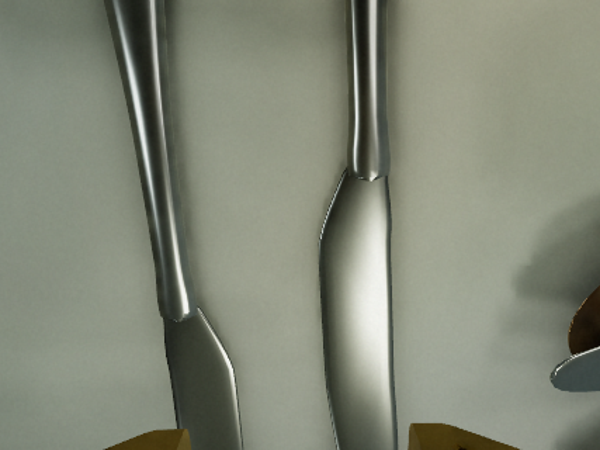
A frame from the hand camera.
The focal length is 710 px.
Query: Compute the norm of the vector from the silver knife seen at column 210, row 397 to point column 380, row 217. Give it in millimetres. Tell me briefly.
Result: My estimate is 70 mm.
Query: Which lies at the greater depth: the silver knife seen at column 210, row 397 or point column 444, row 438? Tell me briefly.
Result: The silver knife seen at column 210, row 397 is further away.
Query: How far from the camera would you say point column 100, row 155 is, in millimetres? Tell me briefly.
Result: About 173 mm from the camera.
